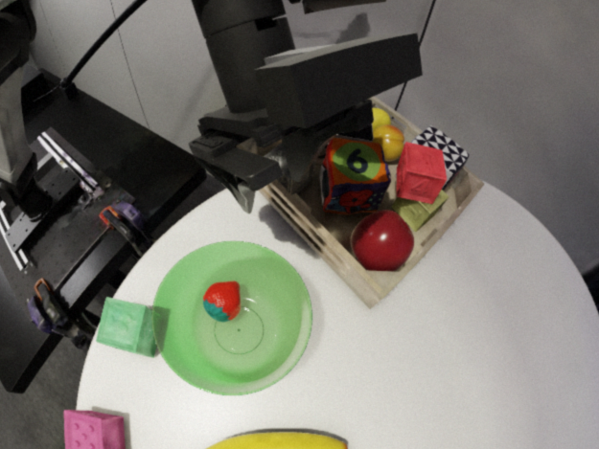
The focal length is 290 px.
Give me the range from the camera to the green cube at [126, 323].
The depth of the green cube at [126, 323] is 0.268 meters.

Estimate how far from the lens the red toy strawberry at [221, 307] is.
The red toy strawberry at [221, 307] has a depth from the camera of 0.295 meters.

So how far away from us is the red toy apple at [389, 235] in this picture?
The red toy apple at [389, 235] is at a depth of 0.316 meters.

As seen in the photo, which lies farther from the camera: the spot at [86, 156] or the spot at [438, 179]?
Comparing the spot at [86, 156] with the spot at [438, 179], the object at greater depth is the spot at [86, 156].

which of the green bowl at [282, 307] and the spot at [136, 12] does the camera see from farther away
Comparing how far the green bowl at [282, 307] and the spot at [136, 12] are from the camera, the farther is the spot at [136, 12].

Which is the more faraway one, the spot at [591, 142] or the red cube at [413, 181]?
Looking at the spot at [591, 142] and the red cube at [413, 181], the one further back is the spot at [591, 142].

